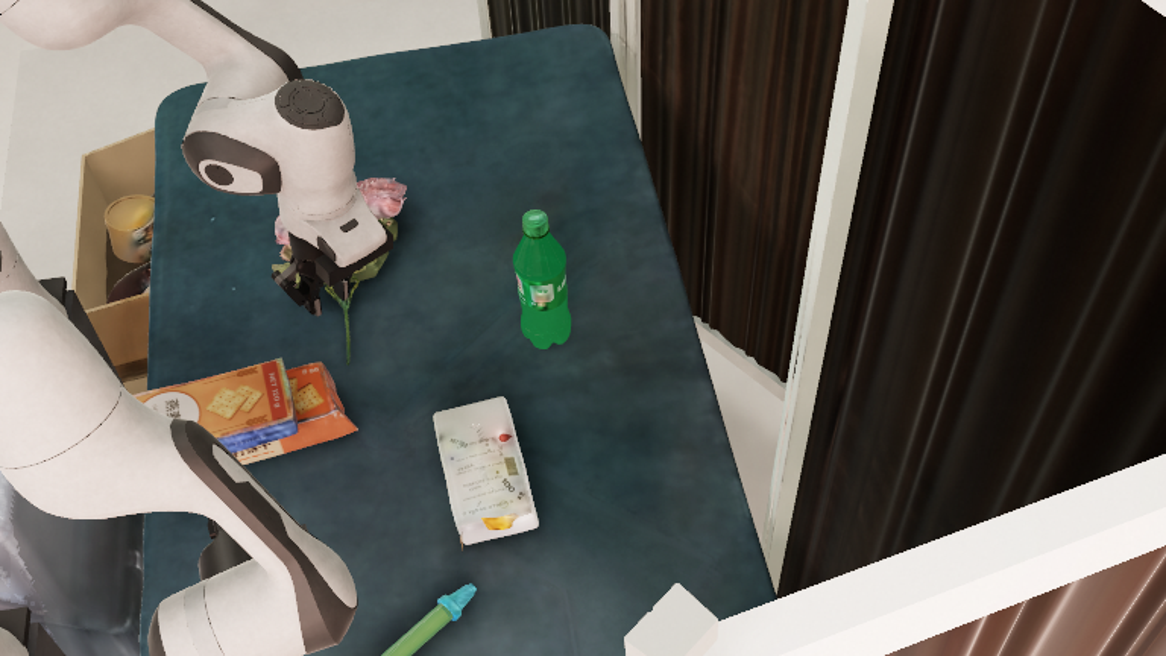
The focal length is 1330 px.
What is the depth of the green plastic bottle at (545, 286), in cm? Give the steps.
Real size ≈ 6.0 cm
Endpoints: (518, 290), (565, 284)
Apparent size = √((565 − 518)² + (290 − 284)²) = 47 px
Depth = focal length × real size ÷ apparent size = 1330 × 6.0 ÷ 47 = 169.8 cm
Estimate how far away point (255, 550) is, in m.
1.110
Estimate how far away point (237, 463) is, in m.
1.119
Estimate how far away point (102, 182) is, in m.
2.542
